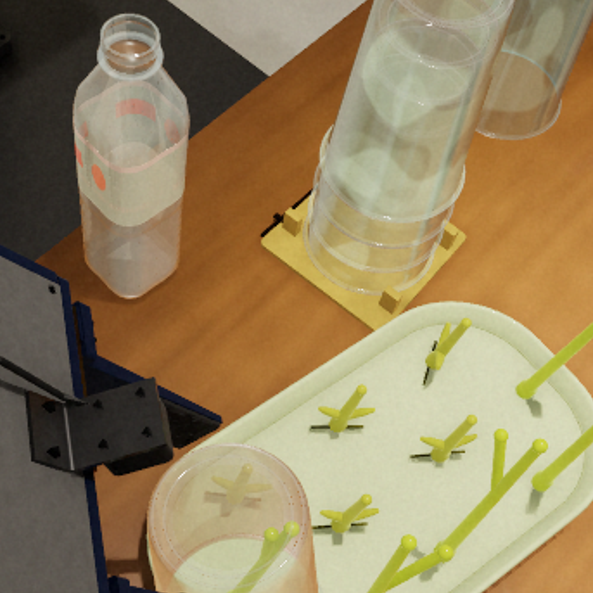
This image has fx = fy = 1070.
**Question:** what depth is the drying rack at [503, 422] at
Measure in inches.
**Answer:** About 26.9 inches.

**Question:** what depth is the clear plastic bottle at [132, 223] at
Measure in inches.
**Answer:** About 25.3 inches.

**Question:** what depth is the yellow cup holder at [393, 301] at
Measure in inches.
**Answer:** About 28.6 inches.

